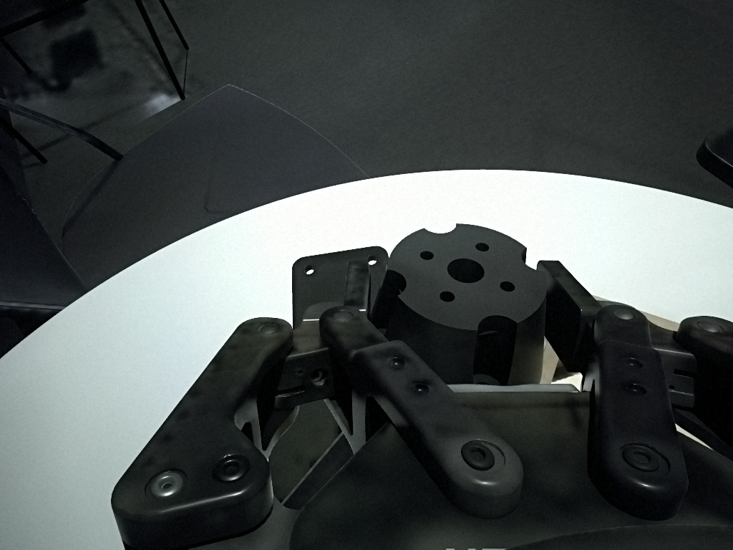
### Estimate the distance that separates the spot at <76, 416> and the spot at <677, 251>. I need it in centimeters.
45.3 cm.

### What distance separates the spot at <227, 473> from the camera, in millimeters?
76 mm.

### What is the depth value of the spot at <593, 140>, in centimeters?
174.9 cm.

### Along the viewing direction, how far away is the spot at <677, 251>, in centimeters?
34.5 cm.

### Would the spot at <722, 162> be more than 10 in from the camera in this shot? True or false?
True.

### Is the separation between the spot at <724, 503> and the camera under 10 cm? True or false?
True.

